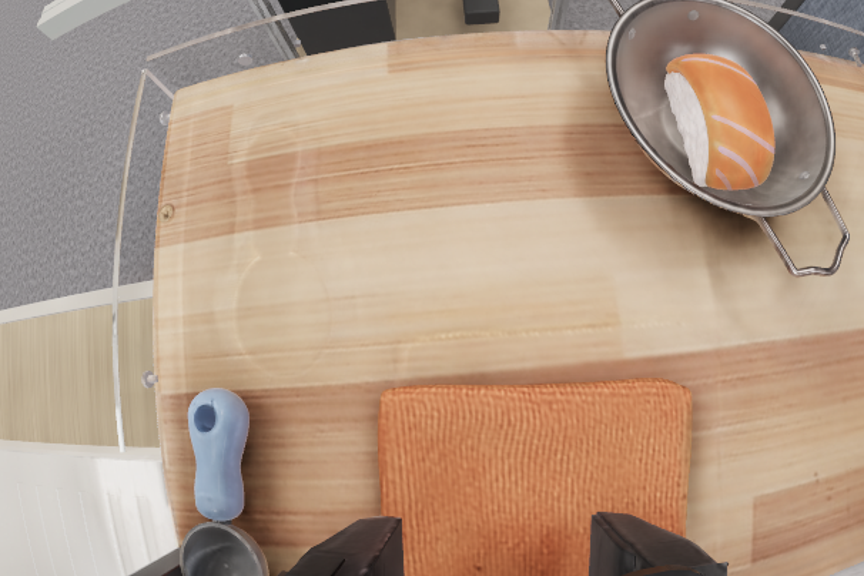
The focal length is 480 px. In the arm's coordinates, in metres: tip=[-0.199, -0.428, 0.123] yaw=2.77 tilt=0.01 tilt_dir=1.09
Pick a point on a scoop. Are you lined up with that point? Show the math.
Scoop: at (216, 439)
Where the gripper would land: (492, 528)
Gap right in the picture ~ -0.093 m
Gap up in the picture ~ 0.027 m
Picture right, in the arm's axes = (cos(yaw), sin(yaw)) = (cos(2.77), sin(2.77)) = (-0.932, 0.363)
Picture up, in the arm's axes = (-sin(yaw), cos(yaw)) = (-0.363, -0.932)
Move = gap right * picture right + gap up * picture up = -0.093 * (-0.932, 0.363) + 0.027 * (-0.363, -0.932) = (0.077, -0.059) m
New position = tip + move = (-0.199, -0.428) + (0.077, -0.059) = (-0.122, -0.487) m
Length of the move = sqrt(0.077**2 + (-0.059)**2) = 0.097 m
Lined up (within 0.02 m)? 0.097 >= 0.02, so no
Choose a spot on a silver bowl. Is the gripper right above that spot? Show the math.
Silver bowl: at (803, 131)
Where the gripper would land: (492, 528)
Gap right in the picture ~ 0.125 m
Gap up in the picture ~ 0.144 m
Picture right, in the arm's axes = (cos(yaw), sin(yaw)) = (cos(2.77), sin(2.77)) = (-0.932, 0.363)
Picture up, in the arm's axes = (-sin(yaw), cos(yaw)) = (-0.363, -0.932)
Move = gap right * picture right + gap up * picture up = 0.125 * (-0.932, 0.363) + 0.144 * (-0.363, -0.932) = (-0.169, -0.089) m
New position = tip + move = (-0.199, -0.428) + (-0.169, -0.089) = (-0.368, -0.517) m
Length of the move = sqrt((-0.169)**2 + (-0.089)**2) = 0.191 m
Lined up (within 0.02 m)? 0.191 >= 0.02, so no
